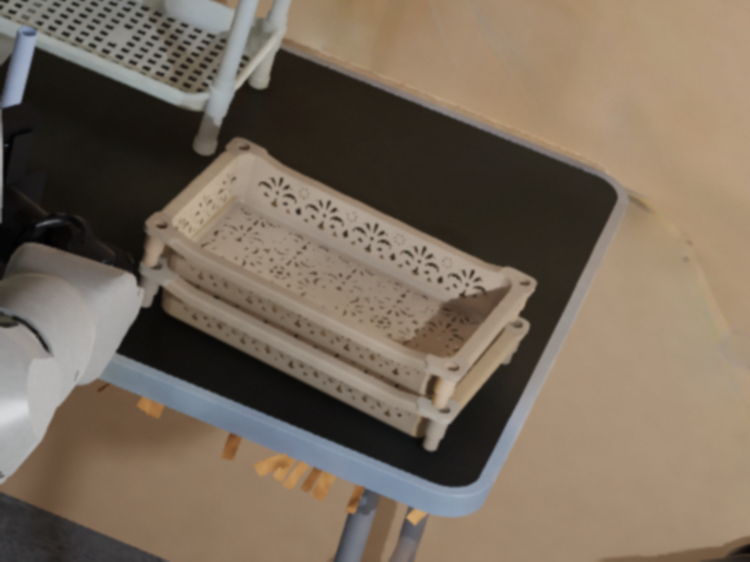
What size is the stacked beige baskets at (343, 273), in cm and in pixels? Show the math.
True size ≈ 31.8 cm
Opposite edges: (179, 193), (489, 345)
Size in the image = √((489 − 179)² + (345 − 193)²) = 345 px
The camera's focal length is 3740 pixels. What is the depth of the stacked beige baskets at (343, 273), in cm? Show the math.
Depth = focal length × true size / size in the image = 3740 × 31.8 / 345 = 344.7 cm
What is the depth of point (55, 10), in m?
3.709
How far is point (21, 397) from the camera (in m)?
2.619
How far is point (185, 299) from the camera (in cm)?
336.1
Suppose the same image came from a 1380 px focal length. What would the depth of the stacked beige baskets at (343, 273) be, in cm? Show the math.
Depth = focal length × true size / size in the image = 1380 × 31.8 / 345 = 127.2 cm
